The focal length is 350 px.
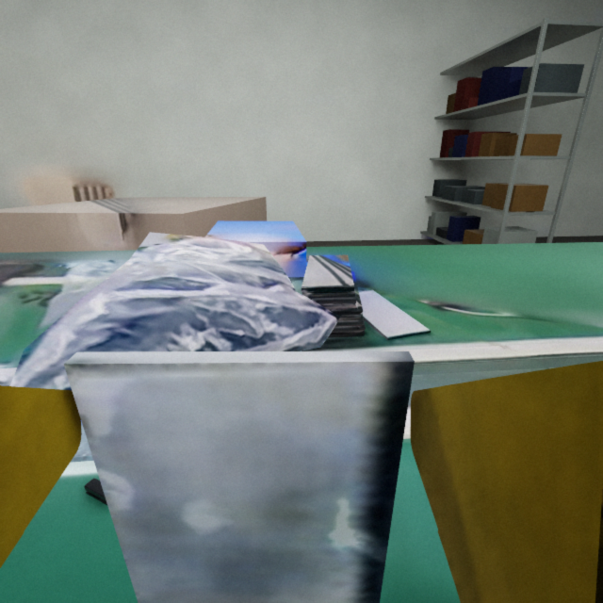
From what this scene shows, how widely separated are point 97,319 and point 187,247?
11.43 inches

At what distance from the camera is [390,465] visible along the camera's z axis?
92mm

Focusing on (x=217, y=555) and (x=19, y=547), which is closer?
(x=217, y=555)

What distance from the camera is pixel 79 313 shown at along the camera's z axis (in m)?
0.422

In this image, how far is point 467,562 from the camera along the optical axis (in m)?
0.056

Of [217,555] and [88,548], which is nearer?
[217,555]

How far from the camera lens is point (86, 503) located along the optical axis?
0.929ft

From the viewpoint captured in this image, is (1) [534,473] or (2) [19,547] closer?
(1) [534,473]

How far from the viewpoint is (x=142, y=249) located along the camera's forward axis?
0.655m

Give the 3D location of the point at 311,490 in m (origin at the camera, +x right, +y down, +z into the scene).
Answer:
(0.003, 0.051, 0.095)

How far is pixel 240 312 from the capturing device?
44.9 cm

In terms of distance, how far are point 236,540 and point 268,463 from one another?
0.105 feet

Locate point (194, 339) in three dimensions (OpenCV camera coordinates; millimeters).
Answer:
(-122, 44, 403)

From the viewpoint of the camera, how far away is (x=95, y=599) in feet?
0.726

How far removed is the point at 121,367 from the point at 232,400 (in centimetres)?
2.6

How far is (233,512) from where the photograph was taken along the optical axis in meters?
0.098

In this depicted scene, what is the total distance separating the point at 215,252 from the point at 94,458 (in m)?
0.565
